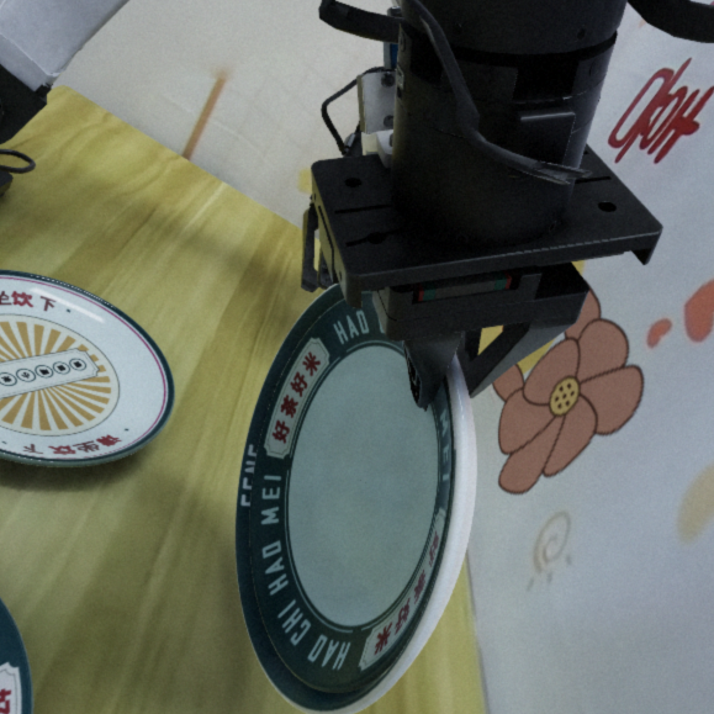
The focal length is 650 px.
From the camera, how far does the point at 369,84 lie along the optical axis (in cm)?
26.1

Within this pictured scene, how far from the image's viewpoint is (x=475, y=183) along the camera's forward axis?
6.91 inches

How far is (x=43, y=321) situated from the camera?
492 mm

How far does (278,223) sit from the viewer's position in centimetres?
90.7

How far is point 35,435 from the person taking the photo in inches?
16.21

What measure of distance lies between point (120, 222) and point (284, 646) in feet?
1.66

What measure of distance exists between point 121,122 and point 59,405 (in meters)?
0.56

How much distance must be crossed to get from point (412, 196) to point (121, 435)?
325 mm

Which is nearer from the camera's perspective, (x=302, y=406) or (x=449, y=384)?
(x=449, y=384)

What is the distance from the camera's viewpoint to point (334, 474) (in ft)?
1.15

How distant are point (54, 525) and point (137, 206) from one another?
0.44 metres

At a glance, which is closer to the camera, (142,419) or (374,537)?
(374,537)

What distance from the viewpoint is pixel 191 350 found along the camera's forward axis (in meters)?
0.58

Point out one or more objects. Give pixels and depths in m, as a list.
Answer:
- white plate (22, 376): 0.445 m

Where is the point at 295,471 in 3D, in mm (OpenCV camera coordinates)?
(-36, 67, 379)

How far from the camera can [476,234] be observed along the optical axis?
188 millimetres

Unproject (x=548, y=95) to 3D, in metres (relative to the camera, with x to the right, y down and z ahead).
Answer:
(0.048, -0.065, 0.160)

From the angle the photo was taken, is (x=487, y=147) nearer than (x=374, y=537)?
Yes
